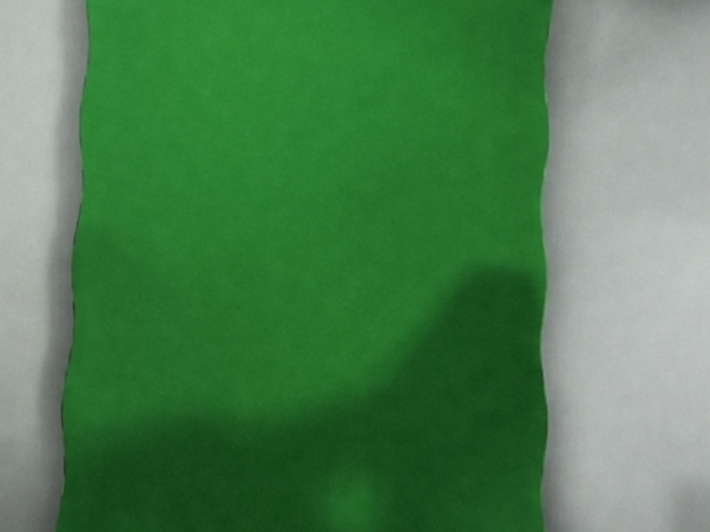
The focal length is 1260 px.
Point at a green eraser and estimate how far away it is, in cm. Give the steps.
Location: (266, 410)
Opposite edges: (82, 181), (543, 186)
Apparent size = √((543 − 82)² + (186 − 181)²) = 461 px
Physical size ≈ 5.3 cm
Distance = focal length × physical size / apparent size = 1260 × 5.3 / 461 = 14.5 cm
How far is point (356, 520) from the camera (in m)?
0.14
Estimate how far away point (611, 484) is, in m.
0.16
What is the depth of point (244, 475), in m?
0.14
